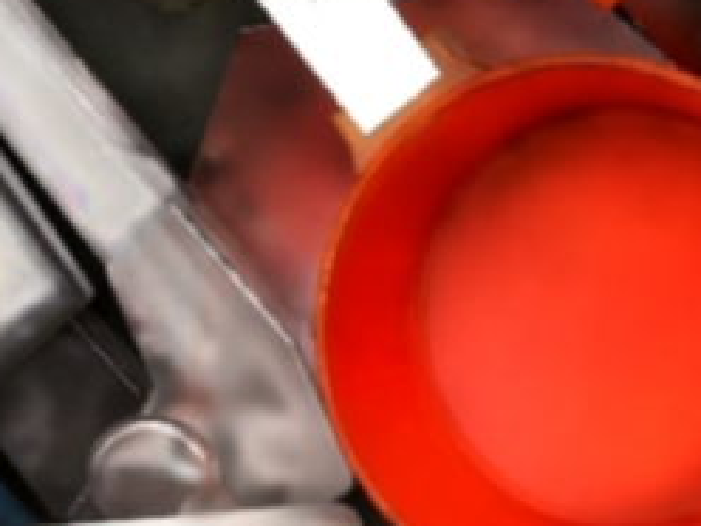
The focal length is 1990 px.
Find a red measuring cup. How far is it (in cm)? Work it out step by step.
Location: (645, 278)
Edges: (368, 497), (598, 54)
Apparent size = sqrt((598 - 368)^2 + (497 - 54)^2) = 499 px
Actual size ≈ 7.2 cm
Depth = focal length * actual size / apparent size = 1990 * 7.2 / 499 = 28.7 cm
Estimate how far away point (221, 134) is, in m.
0.320
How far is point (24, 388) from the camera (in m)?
0.327
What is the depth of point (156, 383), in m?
0.322
